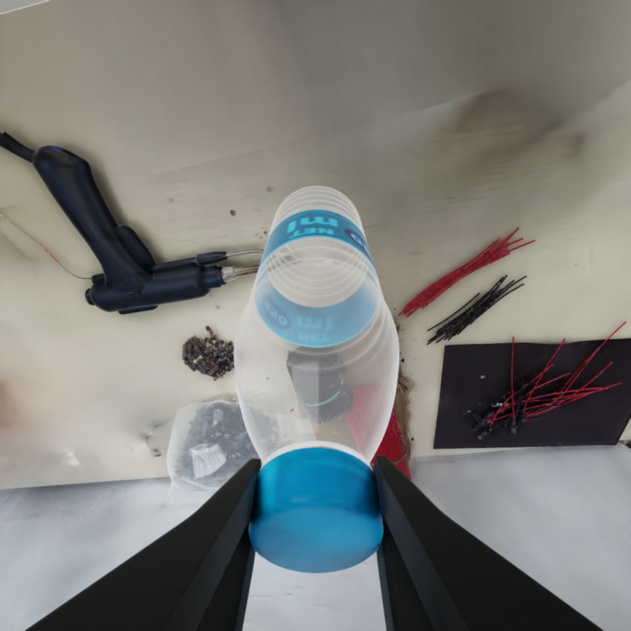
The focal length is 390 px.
<question>What distance is there between the black soldering gun at (127, 284) and the clear plastic water bottle at (333, 371)?</question>
<answer>283 millimetres</answer>
<question>Ranking the clear plastic water bottle at (333, 371) and the black soldering gun at (127, 284) by distance from the camera, which comes out farther?</question>
<answer>the black soldering gun</answer>
<question>Give me the range from the camera to the spot at pixel (357, 185).</question>
<answer>310 millimetres</answer>
